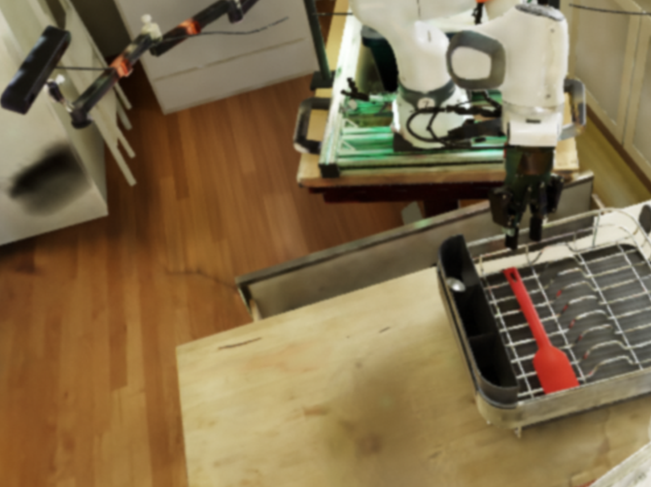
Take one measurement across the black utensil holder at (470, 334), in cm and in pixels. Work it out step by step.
Physical span ≈ 6.9 cm
Edges: (454, 329), (495, 315)
Span in pixels = √((495 − 454)² + (329 − 315)²) = 43 px
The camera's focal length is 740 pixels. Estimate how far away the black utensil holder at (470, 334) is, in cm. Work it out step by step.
Depth = focal length × physical span / span in pixels = 740 × 6.9 / 43 = 118.7 cm
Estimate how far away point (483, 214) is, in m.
1.571
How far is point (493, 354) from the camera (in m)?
1.185
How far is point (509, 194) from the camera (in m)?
1.082
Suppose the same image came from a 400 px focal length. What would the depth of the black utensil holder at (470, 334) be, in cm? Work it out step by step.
Depth = focal length × physical span / span in pixels = 400 × 6.9 / 43 = 64.2 cm
